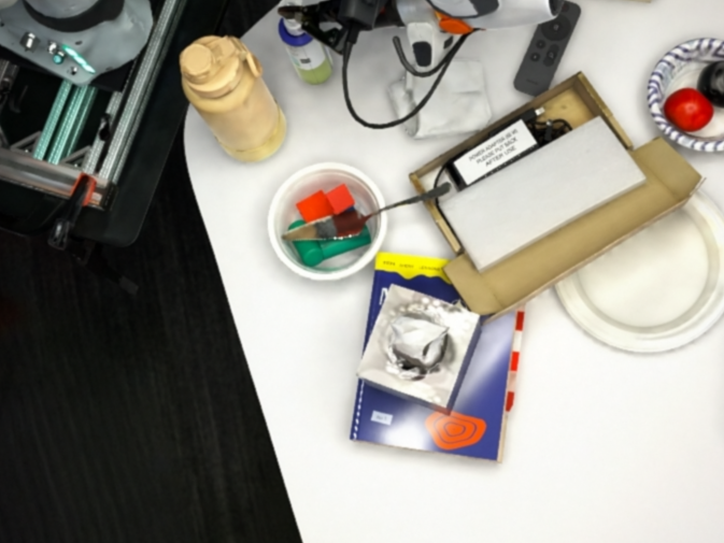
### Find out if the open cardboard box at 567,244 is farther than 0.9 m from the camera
Yes.

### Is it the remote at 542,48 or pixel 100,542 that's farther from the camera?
pixel 100,542

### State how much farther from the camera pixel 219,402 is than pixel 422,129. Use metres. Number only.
0.77

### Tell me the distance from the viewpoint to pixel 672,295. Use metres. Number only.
1.43

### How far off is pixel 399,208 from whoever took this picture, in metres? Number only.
1.50

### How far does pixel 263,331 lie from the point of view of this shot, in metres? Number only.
1.48

